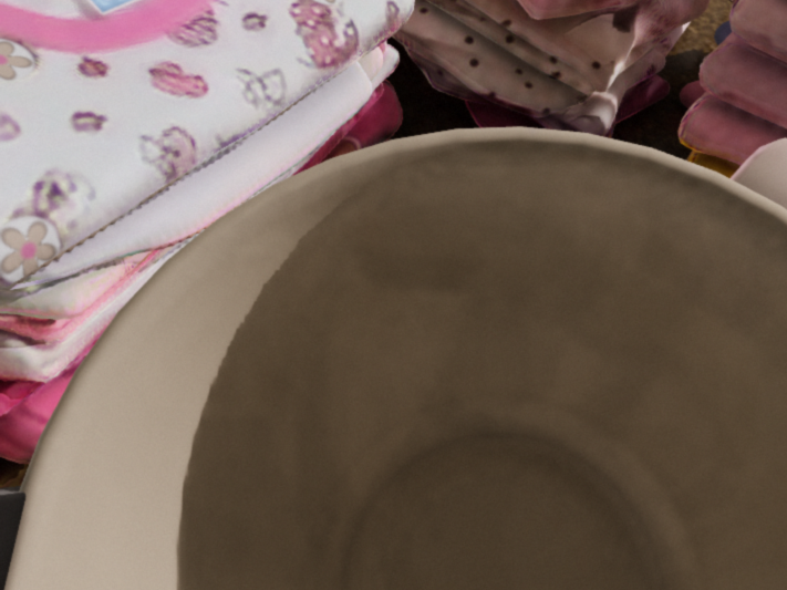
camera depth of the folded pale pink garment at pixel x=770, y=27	26 cm.
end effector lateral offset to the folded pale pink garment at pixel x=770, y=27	11 cm right.
